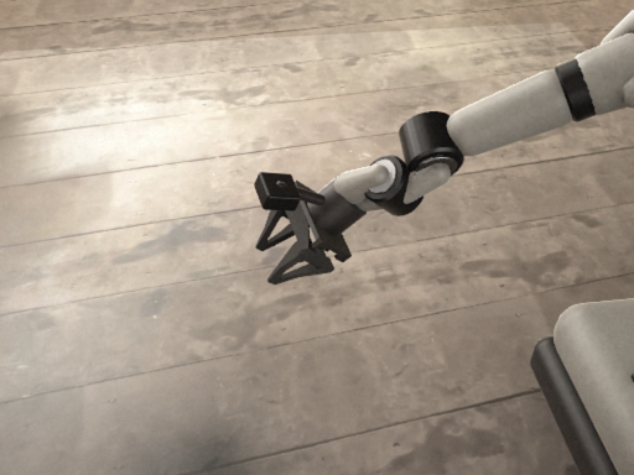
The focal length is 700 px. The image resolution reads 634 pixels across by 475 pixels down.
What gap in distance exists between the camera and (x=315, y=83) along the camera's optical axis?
1.692 meters

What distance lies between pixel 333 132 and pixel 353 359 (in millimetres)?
620

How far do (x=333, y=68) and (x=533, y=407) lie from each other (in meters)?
1.026

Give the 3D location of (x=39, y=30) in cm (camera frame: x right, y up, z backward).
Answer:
(-74.0, 55.2, -185.3)

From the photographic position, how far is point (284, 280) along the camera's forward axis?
864 millimetres

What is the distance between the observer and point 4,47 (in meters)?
1.778

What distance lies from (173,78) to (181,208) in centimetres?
49.2

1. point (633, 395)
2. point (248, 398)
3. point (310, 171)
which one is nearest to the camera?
point (633, 395)

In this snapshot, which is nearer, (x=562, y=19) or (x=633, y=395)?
(x=633, y=395)

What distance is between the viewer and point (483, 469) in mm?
953

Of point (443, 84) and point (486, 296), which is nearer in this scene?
point (486, 296)

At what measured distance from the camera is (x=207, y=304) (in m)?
1.158

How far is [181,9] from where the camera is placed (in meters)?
1.970

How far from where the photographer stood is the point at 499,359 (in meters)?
1.093

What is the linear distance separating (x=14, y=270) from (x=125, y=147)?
38.6 cm

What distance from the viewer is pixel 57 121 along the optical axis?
60.62 inches

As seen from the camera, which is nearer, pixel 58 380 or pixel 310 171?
pixel 58 380

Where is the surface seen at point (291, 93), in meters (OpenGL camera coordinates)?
(-0.060, 0.343, -1.656)

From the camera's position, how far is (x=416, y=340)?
1115 millimetres

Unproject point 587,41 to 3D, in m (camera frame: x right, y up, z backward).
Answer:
(0.738, 0.535, -1.897)

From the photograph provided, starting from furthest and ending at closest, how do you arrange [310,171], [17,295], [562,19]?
[562,19] → [310,171] → [17,295]

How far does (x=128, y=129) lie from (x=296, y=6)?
73.2 cm

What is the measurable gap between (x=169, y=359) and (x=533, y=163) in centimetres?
86.7
